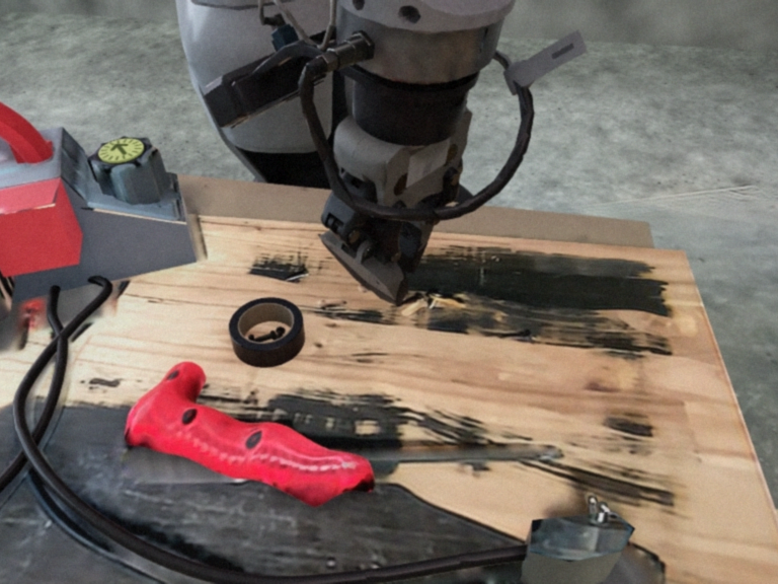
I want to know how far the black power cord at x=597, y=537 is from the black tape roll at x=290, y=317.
around 21.8 cm

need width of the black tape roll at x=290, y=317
around 4.6 cm

